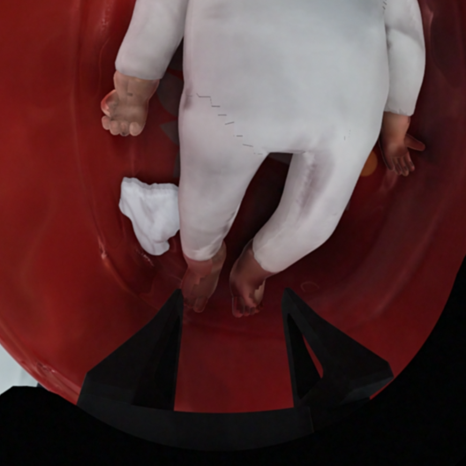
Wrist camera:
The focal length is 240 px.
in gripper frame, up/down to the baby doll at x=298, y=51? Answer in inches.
Up: 5.1 in.
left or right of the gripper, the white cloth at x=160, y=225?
Left.
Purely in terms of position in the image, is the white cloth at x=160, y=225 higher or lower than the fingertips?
Higher.
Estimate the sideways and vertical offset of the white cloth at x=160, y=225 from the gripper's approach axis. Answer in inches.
Left: 2.9 in and down: 1.2 in.
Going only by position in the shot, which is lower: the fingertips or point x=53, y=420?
Point x=53, y=420.
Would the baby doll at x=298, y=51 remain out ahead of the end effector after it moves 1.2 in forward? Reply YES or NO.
YES.
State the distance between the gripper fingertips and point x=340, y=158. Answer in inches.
~4.1 in.
